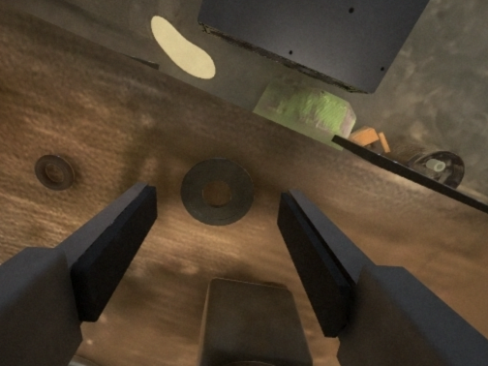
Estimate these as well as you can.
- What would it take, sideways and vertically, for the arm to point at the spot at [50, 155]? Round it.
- 6 cm to the left and 2 cm up
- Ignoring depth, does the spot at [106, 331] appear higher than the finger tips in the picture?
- no
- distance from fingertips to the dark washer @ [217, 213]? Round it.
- about 1 cm
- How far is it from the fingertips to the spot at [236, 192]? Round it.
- about 1 cm
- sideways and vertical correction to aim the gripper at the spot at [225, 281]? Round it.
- 0 cm to the right and 4 cm down
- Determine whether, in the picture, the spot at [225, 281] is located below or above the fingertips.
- below
